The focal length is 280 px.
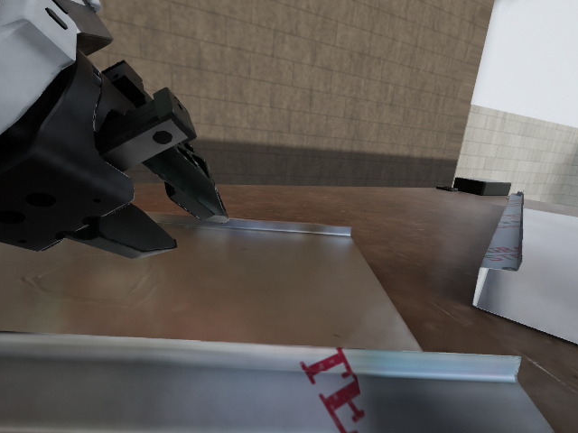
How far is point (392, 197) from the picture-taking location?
838 millimetres

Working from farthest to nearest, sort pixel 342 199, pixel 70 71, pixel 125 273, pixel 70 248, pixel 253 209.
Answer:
pixel 342 199
pixel 253 209
pixel 70 248
pixel 125 273
pixel 70 71

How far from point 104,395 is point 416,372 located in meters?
0.120

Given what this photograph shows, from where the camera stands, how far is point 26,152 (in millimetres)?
66

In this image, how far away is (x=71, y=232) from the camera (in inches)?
4.52

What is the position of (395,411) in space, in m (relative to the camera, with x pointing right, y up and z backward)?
(0.040, -0.073, -0.101)

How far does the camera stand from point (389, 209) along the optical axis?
0.656 meters

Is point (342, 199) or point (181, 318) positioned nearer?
point (181, 318)

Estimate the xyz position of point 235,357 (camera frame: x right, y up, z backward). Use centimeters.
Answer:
(-2.1, -5.7, -11.3)

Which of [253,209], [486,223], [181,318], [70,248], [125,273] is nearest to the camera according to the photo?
[181,318]

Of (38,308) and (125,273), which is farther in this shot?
(125,273)

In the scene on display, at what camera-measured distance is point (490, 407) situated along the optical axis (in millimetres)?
104

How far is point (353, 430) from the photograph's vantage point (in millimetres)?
95

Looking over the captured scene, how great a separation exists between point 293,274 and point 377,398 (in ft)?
0.620

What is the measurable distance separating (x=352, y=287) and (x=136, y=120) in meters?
0.241

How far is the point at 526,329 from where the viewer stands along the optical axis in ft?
0.745

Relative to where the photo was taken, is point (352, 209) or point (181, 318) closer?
point (181, 318)

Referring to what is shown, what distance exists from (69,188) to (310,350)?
9.8 centimetres

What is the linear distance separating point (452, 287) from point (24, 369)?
1.098 ft

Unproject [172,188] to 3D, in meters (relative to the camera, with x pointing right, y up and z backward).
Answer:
(-0.048, 0.012, -0.118)

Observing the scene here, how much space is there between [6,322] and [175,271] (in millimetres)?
116

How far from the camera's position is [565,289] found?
0.301 metres

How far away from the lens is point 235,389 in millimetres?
106
